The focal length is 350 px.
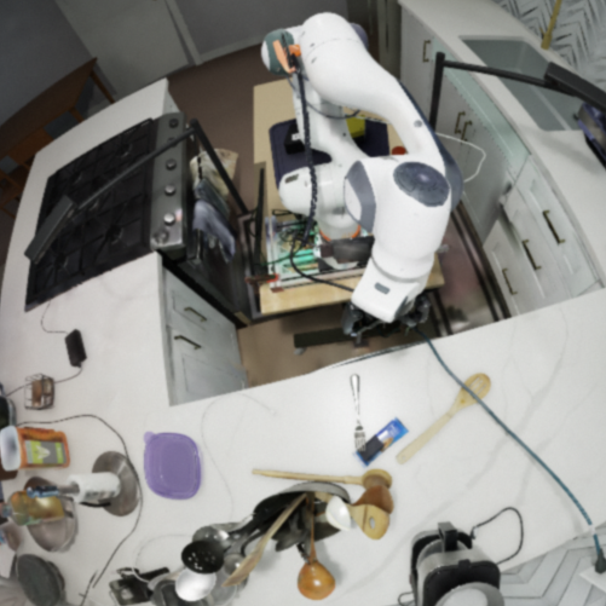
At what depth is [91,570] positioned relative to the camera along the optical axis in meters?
0.761

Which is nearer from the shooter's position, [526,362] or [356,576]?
[356,576]

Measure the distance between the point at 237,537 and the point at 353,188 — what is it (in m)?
0.632

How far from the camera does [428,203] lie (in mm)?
362

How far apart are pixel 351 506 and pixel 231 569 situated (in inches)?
10.49

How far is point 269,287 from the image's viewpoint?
117.6 cm

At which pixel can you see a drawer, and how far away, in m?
(513, 284), 1.475 m

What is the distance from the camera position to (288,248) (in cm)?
121.0

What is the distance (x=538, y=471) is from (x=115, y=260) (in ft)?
4.692

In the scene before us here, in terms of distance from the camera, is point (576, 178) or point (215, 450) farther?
point (576, 178)

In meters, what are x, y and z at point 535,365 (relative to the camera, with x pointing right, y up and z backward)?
(0.589, -0.154, -0.751)

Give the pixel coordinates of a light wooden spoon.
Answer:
[466, 398]

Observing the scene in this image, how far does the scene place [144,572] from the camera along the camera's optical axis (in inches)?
29.18

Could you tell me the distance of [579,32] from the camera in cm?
93.8

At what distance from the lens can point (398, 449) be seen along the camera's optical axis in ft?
2.479

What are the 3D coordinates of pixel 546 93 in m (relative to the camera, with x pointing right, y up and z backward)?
(1.249, 1.143, -1.325)

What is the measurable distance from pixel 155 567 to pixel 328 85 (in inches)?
47.58

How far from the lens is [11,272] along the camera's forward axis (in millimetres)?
1273

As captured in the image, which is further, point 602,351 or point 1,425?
point 1,425
